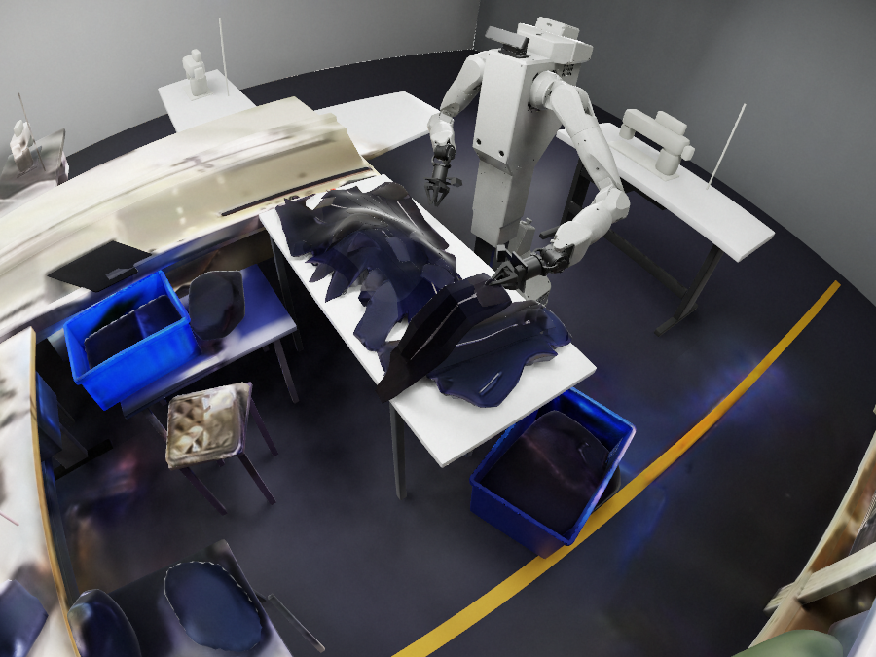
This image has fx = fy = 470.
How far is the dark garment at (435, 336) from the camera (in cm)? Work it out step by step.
Actual size: about 14.3 cm
Opposite edges: (416, 314), (450, 354)
Size in the image = sqrt((450 - 416)^2 + (354 - 314)^2) = 52 px
Distance = focal length * actual size / size in the image = 470 * 14.3 / 52 = 129.2 cm
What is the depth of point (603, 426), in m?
2.140
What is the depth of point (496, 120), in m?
1.605
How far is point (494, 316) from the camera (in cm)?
159.6
